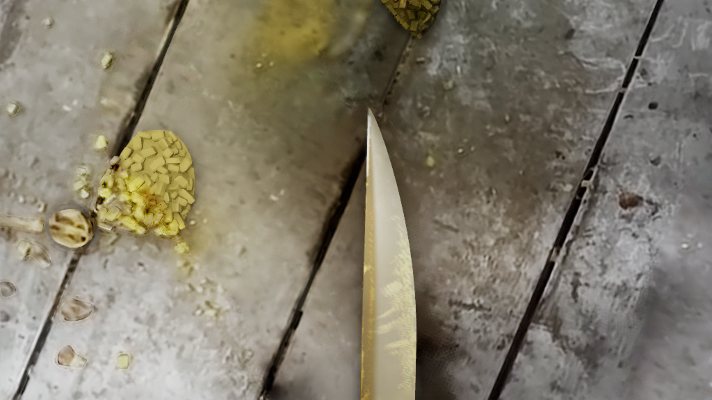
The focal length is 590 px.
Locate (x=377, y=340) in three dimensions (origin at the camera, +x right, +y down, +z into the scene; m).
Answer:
(0.009, 0.056, 0.233)

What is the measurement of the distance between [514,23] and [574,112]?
1.71 inches

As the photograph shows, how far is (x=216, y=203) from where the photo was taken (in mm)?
240

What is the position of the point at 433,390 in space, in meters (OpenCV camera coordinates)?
(0.031, 0.077, 0.238)

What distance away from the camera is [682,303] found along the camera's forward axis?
0.777ft

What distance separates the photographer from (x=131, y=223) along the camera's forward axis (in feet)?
0.767

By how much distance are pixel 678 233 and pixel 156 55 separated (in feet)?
0.734

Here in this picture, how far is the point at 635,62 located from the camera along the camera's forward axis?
0.239 metres

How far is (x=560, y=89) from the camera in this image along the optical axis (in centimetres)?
23.8

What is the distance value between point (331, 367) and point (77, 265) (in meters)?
0.111

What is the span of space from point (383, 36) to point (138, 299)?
0.146m

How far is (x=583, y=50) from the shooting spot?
0.238m

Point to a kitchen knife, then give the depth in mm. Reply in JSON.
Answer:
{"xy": [386, 238], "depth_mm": 235}

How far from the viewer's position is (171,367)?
0.786 feet

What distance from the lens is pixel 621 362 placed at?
0.237m
